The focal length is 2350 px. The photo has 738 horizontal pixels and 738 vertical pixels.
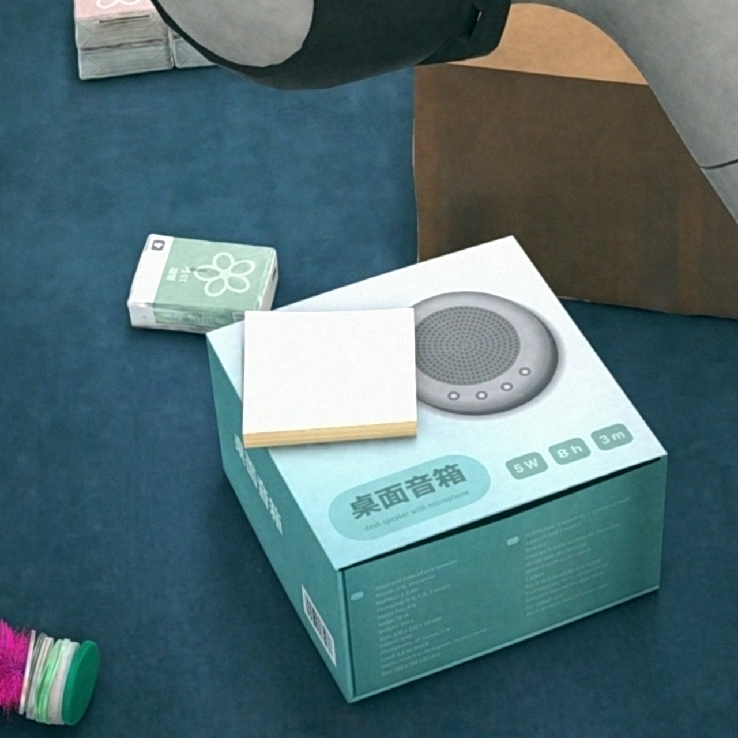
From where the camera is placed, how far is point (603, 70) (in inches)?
45.07

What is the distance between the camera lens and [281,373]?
1.075 m

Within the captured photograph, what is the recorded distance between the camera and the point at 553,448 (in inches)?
41.27

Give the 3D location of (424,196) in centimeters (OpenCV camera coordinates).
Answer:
(2.9, -9.0, 122.5)

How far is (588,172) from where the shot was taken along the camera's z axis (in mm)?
1186

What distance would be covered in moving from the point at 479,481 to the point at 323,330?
0.112 m

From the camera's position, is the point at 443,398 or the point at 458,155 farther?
the point at 458,155

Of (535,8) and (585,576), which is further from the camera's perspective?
(535,8)

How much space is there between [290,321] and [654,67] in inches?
19.22

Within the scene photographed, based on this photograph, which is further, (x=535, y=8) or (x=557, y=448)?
(x=535, y=8)

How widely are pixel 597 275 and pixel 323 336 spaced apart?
207mm

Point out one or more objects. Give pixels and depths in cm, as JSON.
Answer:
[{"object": "feathered shuttlecock", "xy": [53, 695], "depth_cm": 104.9}]

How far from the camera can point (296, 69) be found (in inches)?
24.90

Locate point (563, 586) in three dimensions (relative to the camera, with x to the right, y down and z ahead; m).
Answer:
(0.089, 0.100, 1.078)

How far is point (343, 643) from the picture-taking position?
1041 mm

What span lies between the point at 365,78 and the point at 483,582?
1.460ft

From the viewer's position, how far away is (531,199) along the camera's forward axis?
1.209 metres

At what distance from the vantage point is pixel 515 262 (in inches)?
44.69
